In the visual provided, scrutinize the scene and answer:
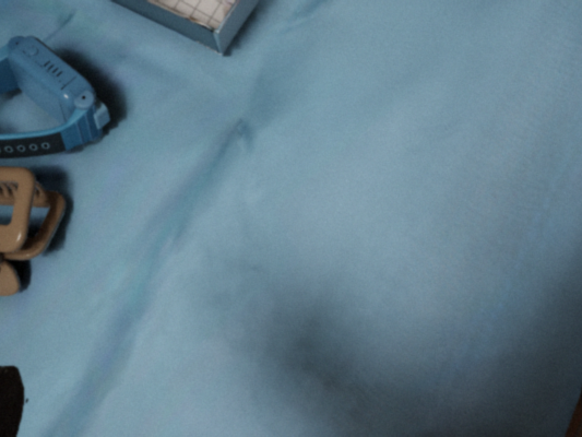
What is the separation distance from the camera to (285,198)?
1.025 ft

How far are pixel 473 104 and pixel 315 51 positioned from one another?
0.094 metres

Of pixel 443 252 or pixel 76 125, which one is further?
pixel 76 125

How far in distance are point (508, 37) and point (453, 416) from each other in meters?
0.169

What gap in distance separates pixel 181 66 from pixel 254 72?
1.54 inches

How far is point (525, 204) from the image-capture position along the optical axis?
296 millimetres

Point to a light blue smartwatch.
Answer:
[11, 63]

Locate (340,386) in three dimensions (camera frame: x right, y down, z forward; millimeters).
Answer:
(20, 69, 283)

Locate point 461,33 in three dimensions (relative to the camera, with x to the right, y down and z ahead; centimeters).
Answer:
(8.0, -8.7, 32.2)

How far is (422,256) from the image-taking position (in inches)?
11.54

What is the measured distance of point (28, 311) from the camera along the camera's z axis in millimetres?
320

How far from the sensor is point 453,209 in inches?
11.68

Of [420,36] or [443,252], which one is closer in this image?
[443,252]

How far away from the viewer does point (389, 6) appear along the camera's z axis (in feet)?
1.142

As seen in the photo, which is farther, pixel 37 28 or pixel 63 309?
pixel 37 28

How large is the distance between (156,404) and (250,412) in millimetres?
41

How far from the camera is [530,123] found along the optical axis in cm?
30.2

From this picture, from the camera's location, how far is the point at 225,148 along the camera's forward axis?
0.335 meters
